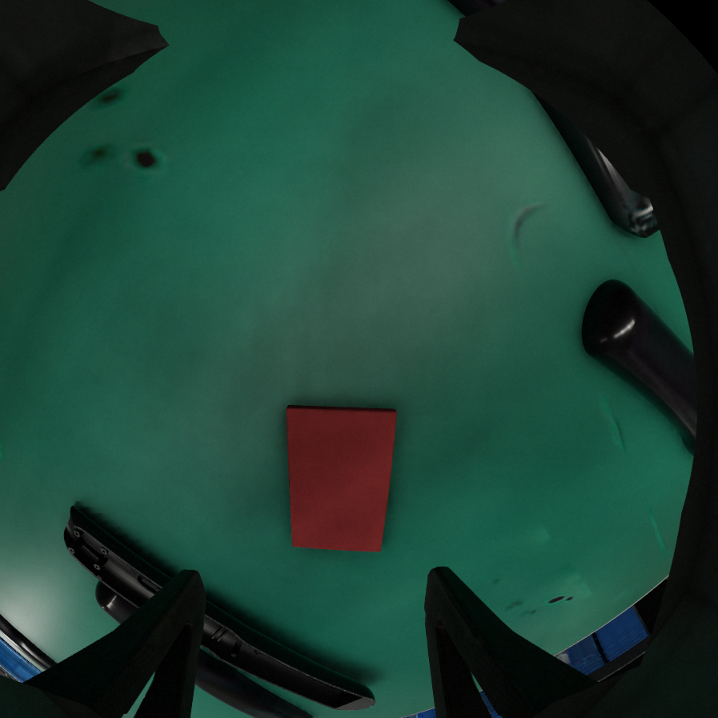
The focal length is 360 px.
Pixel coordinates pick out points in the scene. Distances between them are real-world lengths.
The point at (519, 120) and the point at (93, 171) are 16.6 centimeters apart.
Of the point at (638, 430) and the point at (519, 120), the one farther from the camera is the point at (638, 430).
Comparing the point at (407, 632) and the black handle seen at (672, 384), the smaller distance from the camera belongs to the black handle seen at (672, 384).
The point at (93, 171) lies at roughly 10.6 centimeters from the camera.
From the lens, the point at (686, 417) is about 11.7 centimeters away.
